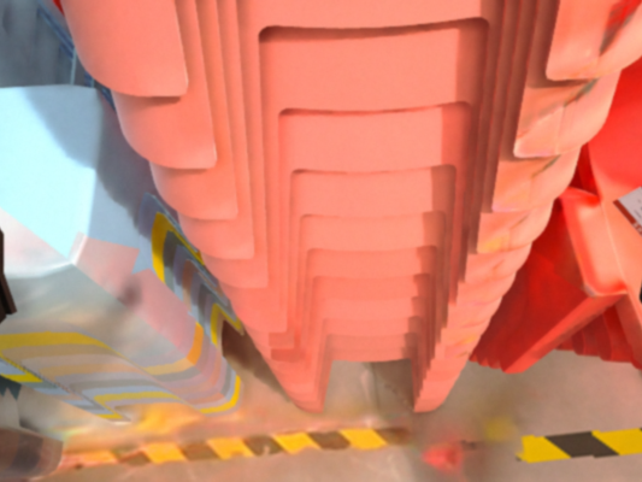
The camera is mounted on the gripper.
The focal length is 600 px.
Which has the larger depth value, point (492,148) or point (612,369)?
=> point (612,369)
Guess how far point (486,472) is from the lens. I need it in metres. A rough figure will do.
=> 1.16 m
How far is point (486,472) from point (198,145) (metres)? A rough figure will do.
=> 1.02 m
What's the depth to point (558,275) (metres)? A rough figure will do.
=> 0.62 m
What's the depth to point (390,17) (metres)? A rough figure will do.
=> 0.32 m
